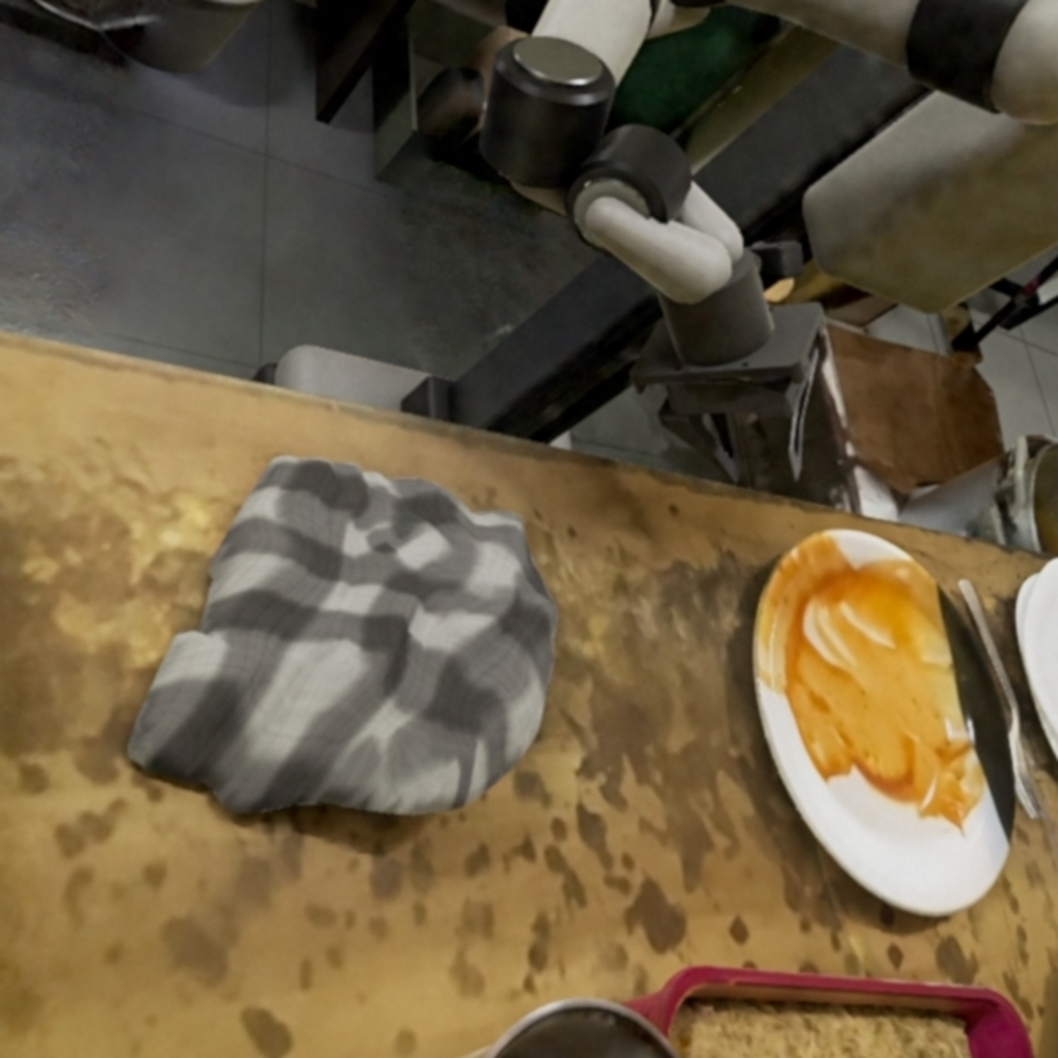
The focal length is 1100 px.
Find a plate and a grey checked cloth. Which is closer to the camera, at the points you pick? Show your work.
Plate: pixel (870, 762), depth ≈ 76.4 cm
Grey checked cloth: pixel (300, 628), depth ≈ 51.7 cm
Comparison: 51.7 < 76.4
Closer: grey checked cloth
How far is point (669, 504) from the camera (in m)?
0.76
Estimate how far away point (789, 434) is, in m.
0.62
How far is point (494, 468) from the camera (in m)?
0.68
